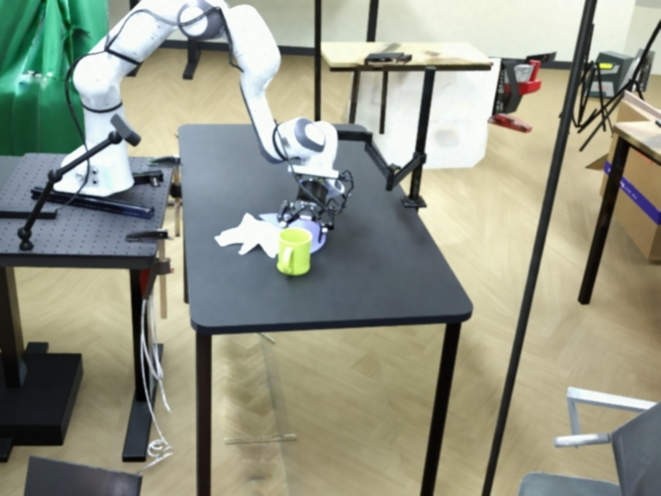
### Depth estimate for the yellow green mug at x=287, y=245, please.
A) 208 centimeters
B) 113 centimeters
A

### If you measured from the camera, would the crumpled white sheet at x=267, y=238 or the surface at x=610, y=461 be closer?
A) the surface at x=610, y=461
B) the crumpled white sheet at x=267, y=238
B

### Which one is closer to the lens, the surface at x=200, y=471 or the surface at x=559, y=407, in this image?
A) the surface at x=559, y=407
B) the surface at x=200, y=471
B

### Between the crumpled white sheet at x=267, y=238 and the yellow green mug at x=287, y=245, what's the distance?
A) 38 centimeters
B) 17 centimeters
B

